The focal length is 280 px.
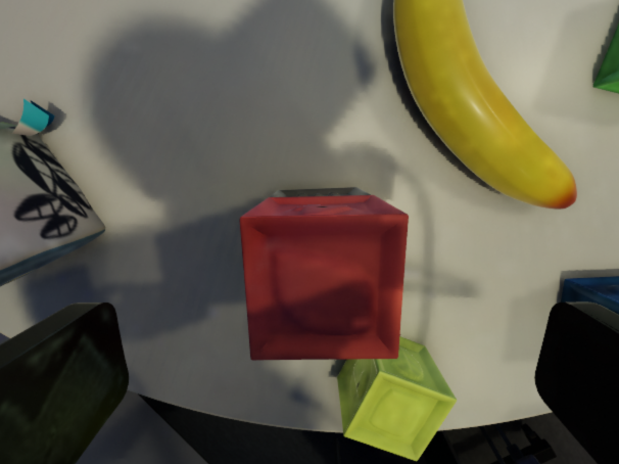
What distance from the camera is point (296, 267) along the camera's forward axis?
0.094 metres

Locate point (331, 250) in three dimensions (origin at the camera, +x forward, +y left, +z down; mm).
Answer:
(95, -8, 7)

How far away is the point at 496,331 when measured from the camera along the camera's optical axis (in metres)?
0.218

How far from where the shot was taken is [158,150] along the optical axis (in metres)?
0.189

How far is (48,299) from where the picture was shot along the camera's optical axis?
0.707 ft

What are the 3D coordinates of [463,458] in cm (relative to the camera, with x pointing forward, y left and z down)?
(119.4, -66.9, 98.2)

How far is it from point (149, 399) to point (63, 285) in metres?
1.205

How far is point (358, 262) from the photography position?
9.5cm

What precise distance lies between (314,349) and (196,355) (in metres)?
0.165

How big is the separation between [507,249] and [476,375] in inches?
4.28

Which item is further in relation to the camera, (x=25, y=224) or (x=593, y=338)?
(x=25, y=224)

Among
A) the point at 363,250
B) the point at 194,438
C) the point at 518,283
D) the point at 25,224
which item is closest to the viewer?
the point at 363,250

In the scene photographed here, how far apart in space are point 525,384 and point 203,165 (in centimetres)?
30.7

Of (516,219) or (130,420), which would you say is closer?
(516,219)

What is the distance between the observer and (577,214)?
195 millimetres

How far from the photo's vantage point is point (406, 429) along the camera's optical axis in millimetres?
179

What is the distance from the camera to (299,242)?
9.4 centimetres
